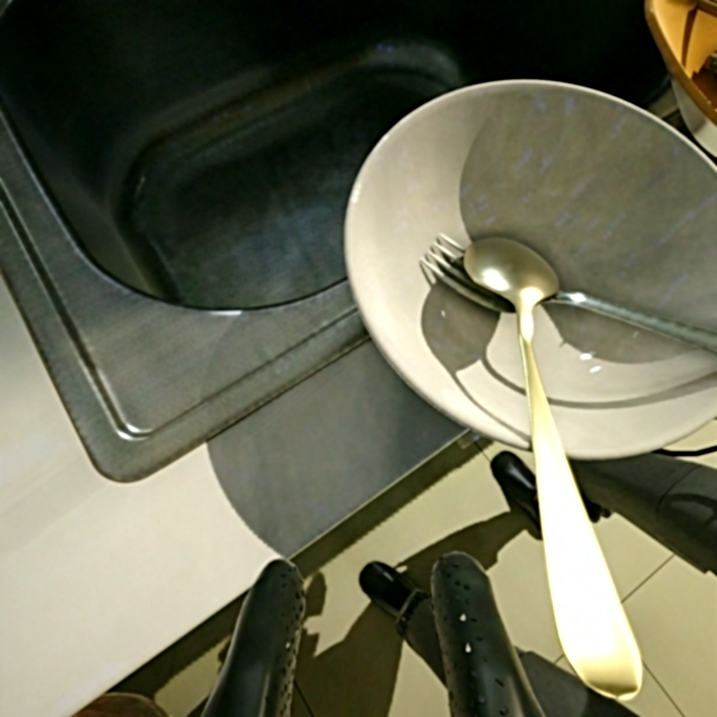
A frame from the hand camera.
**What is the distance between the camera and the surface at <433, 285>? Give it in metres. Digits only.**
0.232

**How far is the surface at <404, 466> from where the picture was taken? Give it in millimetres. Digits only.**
214

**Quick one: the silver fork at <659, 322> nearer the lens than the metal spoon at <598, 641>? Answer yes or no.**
No.

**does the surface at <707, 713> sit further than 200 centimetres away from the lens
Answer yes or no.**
No.

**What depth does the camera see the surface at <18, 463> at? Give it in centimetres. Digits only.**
21.0

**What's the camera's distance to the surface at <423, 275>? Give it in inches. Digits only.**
9.1

